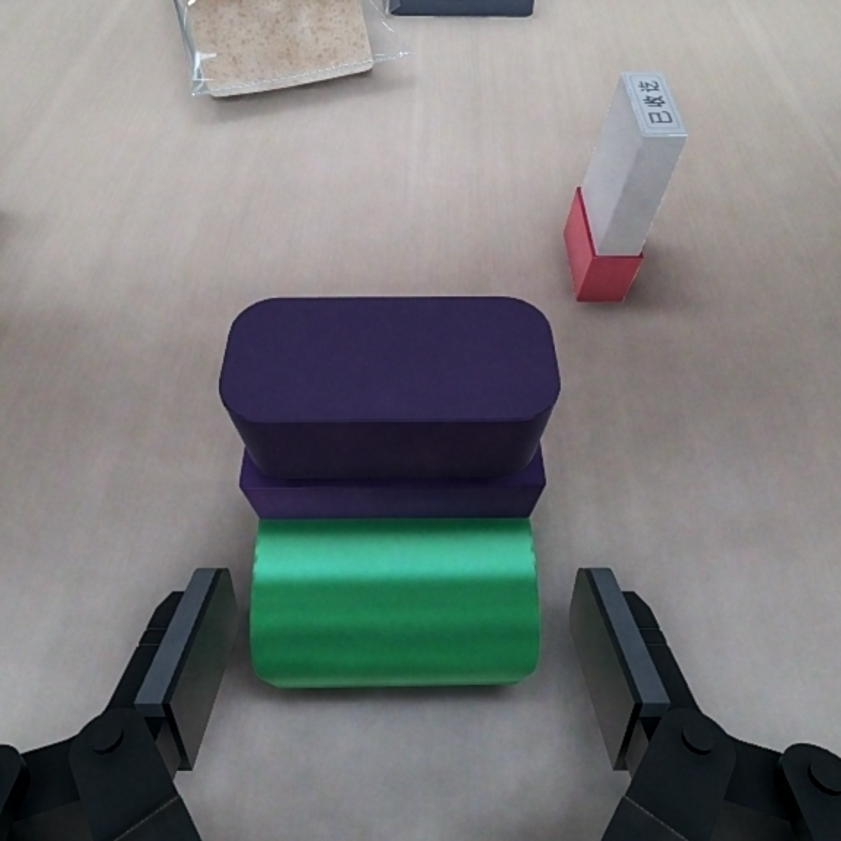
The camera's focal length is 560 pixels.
Q1. What vertical correction in the tool frame aligns the tool tip with the point at x=355, y=102? Measure in mm.
A1. up 108 millimetres

Q2. State whether the point at x=355, y=102 appears left or right of the gripper.
A2. left

Q3. would 100 millimetres of forward travel leave the gripper short of the point at x=355, y=102
A3. yep

